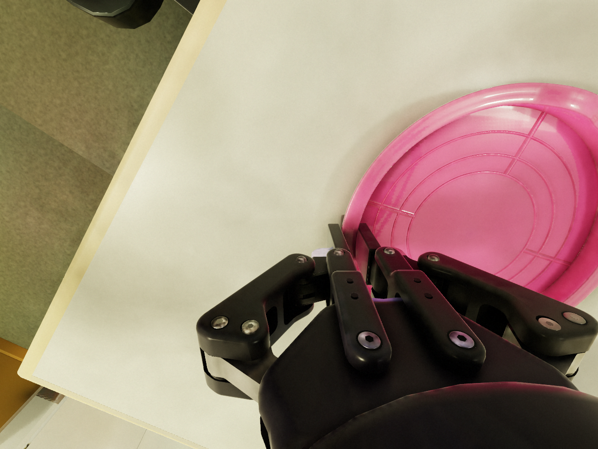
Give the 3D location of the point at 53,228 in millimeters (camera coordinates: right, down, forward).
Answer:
(-919, 15, 1002)

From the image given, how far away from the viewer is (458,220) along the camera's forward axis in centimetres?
17.5

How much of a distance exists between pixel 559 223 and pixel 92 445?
5.817 ft

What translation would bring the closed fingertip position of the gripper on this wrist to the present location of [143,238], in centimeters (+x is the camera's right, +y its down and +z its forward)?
(-14.0, 0.1, 1.4)

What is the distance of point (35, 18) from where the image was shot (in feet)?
2.499

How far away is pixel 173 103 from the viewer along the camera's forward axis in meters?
0.155

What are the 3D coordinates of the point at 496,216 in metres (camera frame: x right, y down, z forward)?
(0.128, -0.005, 0.174)

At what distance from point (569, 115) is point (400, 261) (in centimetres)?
12.4

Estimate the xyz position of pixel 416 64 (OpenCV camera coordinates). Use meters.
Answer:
(0.065, -0.088, 0.148)

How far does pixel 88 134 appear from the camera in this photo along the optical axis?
2.881ft

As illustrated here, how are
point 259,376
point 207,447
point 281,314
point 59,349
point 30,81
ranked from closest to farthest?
1. point 259,376
2. point 281,314
3. point 59,349
4. point 207,447
5. point 30,81

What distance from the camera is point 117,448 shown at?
4.027 feet

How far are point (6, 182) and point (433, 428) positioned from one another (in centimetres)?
138.6

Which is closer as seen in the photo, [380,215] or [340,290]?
[340,290]

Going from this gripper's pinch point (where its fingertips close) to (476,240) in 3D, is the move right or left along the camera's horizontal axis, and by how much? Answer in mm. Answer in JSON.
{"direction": "right", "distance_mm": 88}

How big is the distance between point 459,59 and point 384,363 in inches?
6.40

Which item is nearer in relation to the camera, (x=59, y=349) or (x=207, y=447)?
(x=59, y=349)

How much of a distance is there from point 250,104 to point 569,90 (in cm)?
16.1

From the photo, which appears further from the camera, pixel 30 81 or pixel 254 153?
pixel 30 81

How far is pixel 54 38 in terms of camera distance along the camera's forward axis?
2.557 feet

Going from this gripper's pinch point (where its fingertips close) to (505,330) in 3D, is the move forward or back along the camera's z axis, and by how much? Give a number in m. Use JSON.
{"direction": "back", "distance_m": 0.077}

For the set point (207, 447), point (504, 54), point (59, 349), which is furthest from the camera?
point (207, 447)

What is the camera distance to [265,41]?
14.4 cm

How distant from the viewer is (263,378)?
7.2 cm

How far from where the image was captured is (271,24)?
14.1cm

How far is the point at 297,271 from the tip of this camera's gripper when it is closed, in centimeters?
6.8

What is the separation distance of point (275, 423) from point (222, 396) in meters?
0.225
